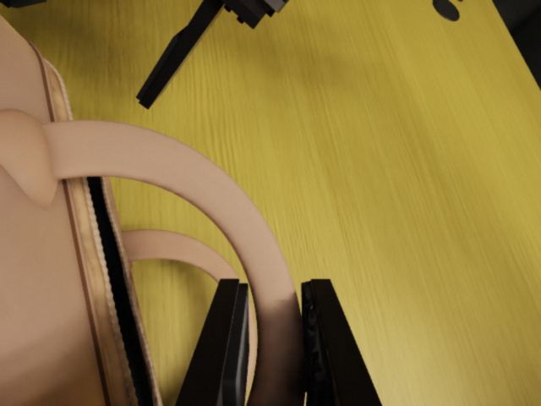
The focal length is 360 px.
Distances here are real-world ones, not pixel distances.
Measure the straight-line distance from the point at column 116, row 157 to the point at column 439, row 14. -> about 671 mm
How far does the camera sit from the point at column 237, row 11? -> about 179 mm
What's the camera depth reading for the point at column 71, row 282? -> about 122 mm
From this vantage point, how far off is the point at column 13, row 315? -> about 97 mm
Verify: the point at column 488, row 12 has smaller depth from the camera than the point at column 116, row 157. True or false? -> false
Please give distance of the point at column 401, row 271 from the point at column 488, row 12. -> about 591 mm
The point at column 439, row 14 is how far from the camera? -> about 618 mm
